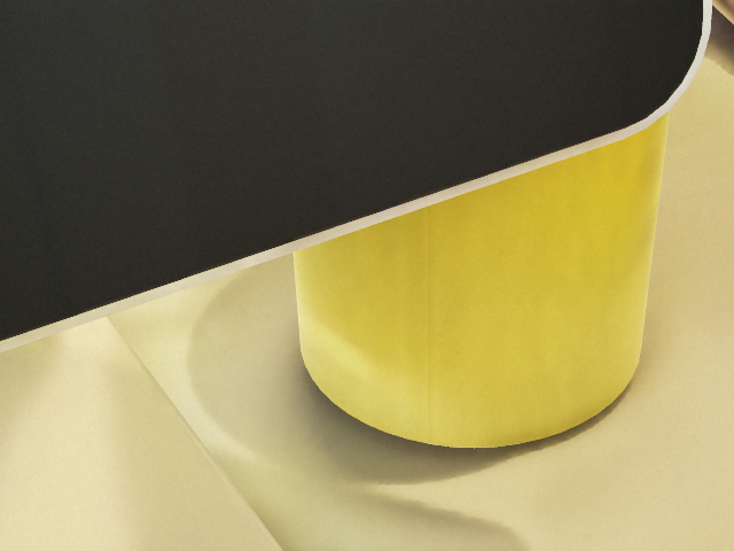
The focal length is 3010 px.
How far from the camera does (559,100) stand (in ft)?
1.380

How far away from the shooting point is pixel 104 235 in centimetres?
39.2

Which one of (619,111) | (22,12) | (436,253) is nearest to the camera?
(22,12)

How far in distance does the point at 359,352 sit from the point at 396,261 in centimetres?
2.5

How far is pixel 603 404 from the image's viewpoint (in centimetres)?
52.2

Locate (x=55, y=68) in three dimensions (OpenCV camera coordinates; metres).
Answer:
(-0.039, -0.026, 0.379)

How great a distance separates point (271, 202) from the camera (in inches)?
15.87

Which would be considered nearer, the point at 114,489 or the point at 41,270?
the point at 41,270

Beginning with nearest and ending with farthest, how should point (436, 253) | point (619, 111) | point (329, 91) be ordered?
1. point (329, 91)
2. point (619, 111)
3. point (436, 253)

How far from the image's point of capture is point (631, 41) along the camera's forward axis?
42.3 cm

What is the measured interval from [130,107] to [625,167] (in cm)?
12.5

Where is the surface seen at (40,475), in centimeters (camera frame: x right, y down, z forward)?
(-5.4, 3.3, 49.6)

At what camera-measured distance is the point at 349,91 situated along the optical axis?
0.402 meters

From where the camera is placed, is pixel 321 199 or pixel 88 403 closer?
pixel 321 199

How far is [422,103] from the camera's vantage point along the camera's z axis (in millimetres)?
409

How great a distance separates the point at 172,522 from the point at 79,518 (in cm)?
1.5

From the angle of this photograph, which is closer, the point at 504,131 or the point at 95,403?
the point at 504,131

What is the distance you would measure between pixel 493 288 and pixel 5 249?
0.126 meters

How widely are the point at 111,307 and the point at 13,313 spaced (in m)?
0.015

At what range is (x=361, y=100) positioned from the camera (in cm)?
40.4

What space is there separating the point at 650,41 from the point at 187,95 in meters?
0.073

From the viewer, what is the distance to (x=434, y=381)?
0.506 metres

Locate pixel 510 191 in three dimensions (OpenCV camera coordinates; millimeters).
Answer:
(23, -13, 479)
